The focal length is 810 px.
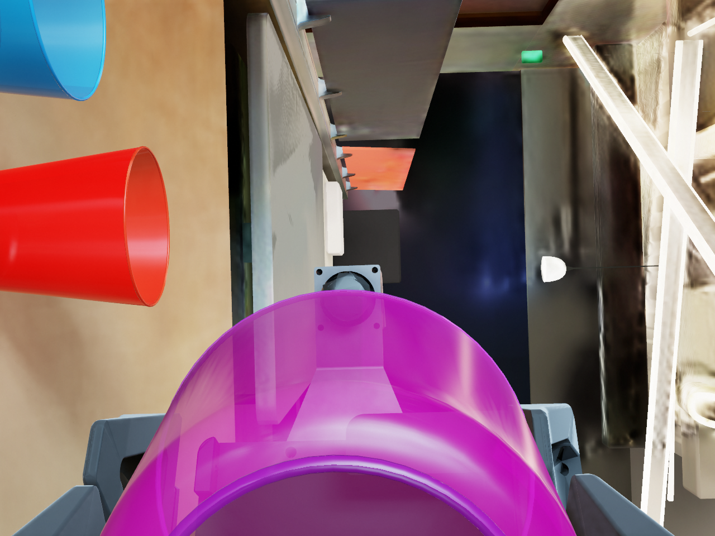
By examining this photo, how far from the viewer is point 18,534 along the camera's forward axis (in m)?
0.089

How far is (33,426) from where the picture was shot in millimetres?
453

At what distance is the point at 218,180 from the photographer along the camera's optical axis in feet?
3.360

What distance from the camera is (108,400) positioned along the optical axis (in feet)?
1.905

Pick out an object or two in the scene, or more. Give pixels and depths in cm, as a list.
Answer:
- red plastic cup (82, 224): 35.6 cm

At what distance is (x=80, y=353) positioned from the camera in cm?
52.8

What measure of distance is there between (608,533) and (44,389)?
0.434 meters

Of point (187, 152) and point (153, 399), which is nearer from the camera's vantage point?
point (153, 399)

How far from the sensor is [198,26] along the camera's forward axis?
93.2 centimetres

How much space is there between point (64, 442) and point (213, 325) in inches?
18.64

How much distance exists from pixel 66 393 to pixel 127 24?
312 mm

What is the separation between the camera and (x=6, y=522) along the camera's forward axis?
0.417m

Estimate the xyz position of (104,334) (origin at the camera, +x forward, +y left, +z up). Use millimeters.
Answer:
(576, 180, -47)

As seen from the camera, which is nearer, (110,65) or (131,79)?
(110,65)

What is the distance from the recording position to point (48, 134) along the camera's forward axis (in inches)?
19.14

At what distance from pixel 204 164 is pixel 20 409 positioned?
1.782 ft

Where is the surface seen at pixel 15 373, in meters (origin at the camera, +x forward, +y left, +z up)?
(0.432, 0.182, -0.056)

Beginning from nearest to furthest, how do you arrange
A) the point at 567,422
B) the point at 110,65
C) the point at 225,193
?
the point at 567,422 < the point at 110,65 < the point at 225,193
